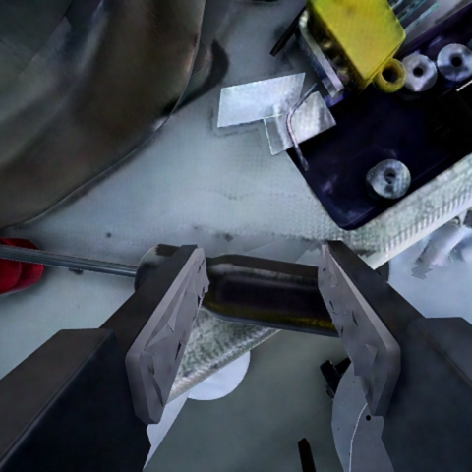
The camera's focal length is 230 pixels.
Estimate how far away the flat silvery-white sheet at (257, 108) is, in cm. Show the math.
Real span ~ 3.6 cm
Edges: (219, 102), (286, 114)
Apparent span = sqrt((286 - 219)**2 + (114 - 102)**2) = 68 px
Depth = focal length * real span / apparent span = 230 * 3.6 / 68 = 12.2 cm
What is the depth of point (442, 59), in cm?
13.0
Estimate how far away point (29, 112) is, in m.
0.111
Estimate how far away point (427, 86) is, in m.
0.129
